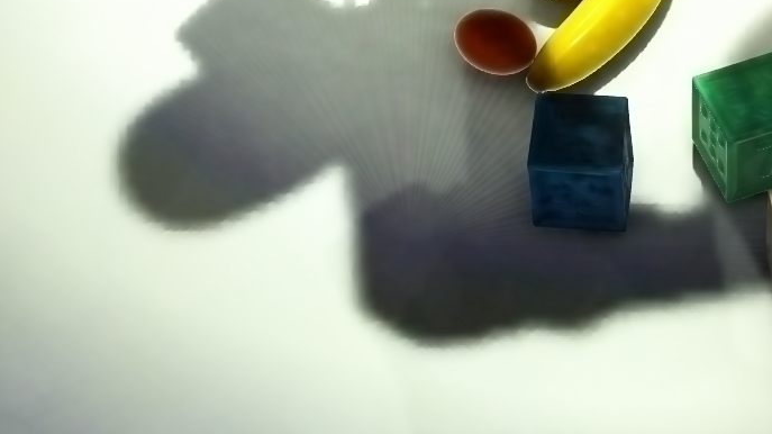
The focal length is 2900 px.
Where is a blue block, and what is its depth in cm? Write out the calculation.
Pixel: (590, 173)
Endpoints: (576, 229), (584, 94)
Apparent size = √((584 − 576)² + (229 − 94)²) = 135 px
Real size ≈ 7.7 cm
Distance from the camera = focal length × real size ÷ apparent size = 2900 × 7.7 ÷ 135 = 165.4 cm
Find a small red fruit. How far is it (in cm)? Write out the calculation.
Pixel: (500, 52)
Endpoints: (485, 71), (505, 11)
Apparent size = √((505 − 485)² + (71 − 11)²) = 63 px
Real size ≈ 3.8 cm
Distance from the camera = focal length × real size ÷ apparent size = 2900 × 3.8 ÷ 63 = 174.9 cm
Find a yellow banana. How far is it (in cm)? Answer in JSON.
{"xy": [563, 65], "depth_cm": 170.5}
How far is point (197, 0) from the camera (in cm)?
179.6
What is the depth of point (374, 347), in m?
1.602
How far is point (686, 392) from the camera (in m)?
1.570
